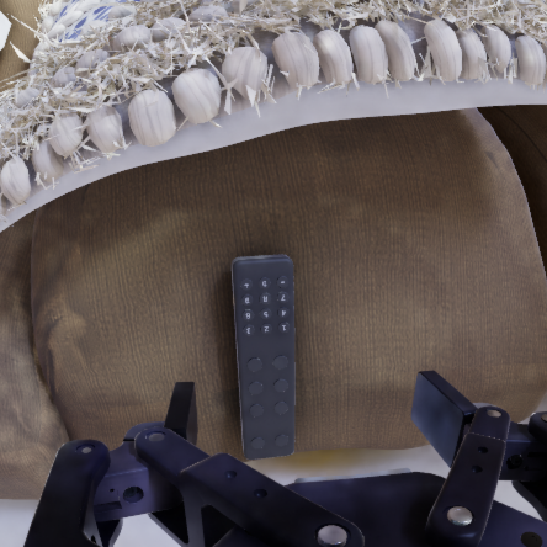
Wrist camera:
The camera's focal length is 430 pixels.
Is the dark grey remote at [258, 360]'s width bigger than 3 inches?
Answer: No.
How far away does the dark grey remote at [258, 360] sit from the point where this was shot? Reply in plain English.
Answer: The range from the camera to the dark grey remote at [258, 360] is 32.0 centimeters.
